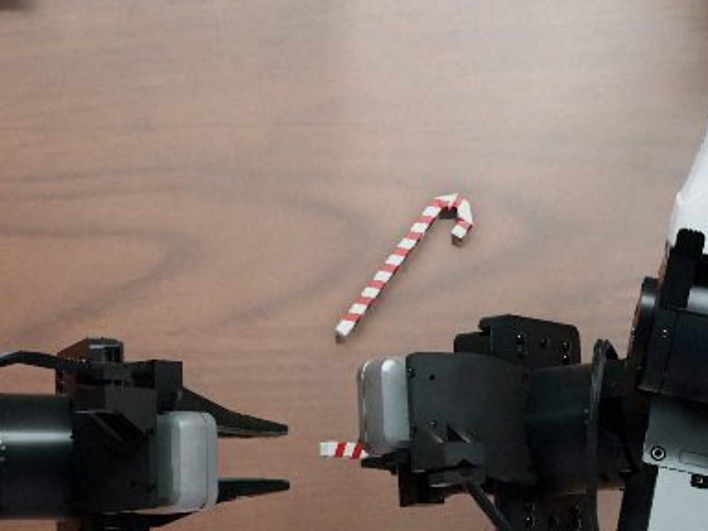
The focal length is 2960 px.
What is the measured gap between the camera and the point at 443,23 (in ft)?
5.253

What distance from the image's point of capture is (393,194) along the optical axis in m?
1.572

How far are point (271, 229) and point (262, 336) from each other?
5.9 cm

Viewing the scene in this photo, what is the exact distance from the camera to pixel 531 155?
157.8 cm

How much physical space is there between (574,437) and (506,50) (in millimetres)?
364

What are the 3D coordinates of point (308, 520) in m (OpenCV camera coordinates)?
(-0.023, 0.131, 1.520)

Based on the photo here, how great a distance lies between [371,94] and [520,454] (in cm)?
34.7

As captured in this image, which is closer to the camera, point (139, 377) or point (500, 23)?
point (139, 377)

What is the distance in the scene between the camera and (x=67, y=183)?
1574 mm

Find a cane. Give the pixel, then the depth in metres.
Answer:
[336, 448], 1.365 metres

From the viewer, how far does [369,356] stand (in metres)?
1.546

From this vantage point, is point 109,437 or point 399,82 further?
point 399,82

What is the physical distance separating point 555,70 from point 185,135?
202 millimetres

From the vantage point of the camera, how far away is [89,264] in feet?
5.121

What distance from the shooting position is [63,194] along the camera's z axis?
1572 millimetres

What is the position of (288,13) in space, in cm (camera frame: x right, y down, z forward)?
(-3.5, -13.6, 160.3)

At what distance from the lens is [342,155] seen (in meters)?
1.579
